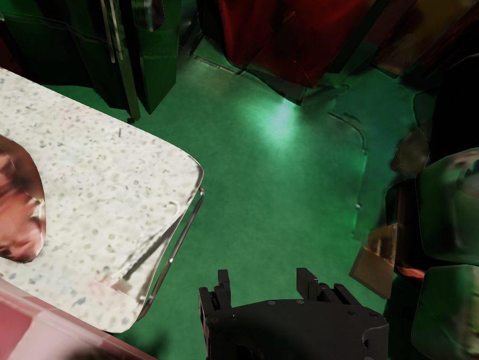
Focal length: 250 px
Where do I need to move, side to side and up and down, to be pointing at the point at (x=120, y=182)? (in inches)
Left 7.4 inches and up 2.5 inches

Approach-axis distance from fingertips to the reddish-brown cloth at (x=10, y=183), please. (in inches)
7.6 inches

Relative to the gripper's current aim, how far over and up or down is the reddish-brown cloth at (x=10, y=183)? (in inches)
Left 13.1 inches and up 2.6 inches

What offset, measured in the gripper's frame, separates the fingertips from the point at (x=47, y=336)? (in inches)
Left 8.5 inches, down 3.8 inches and forward 3.4 inches

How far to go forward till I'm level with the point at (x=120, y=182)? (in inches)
9.3 inches

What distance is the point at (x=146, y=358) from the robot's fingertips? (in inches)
8.2 inches

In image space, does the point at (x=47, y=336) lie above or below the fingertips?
Below

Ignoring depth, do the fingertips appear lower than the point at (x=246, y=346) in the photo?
No

